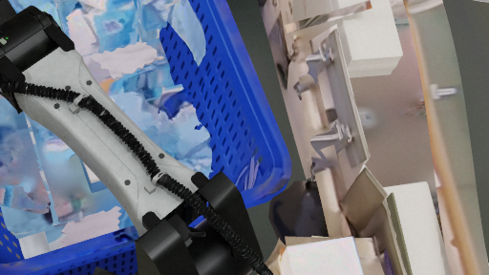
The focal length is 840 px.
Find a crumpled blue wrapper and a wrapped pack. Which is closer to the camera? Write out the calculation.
Crumpled blue wrapper: pixel (25, 195), depth ≈ 141.7 cm
Wrapped pack: pixel (175, 117), depth ≈ 160.9 cm
Depths: 141.7 < 160.9
Answer: crumpled blue wrapper
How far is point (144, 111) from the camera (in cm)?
162.2
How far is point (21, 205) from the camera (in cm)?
142.5
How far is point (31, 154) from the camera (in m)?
1.455
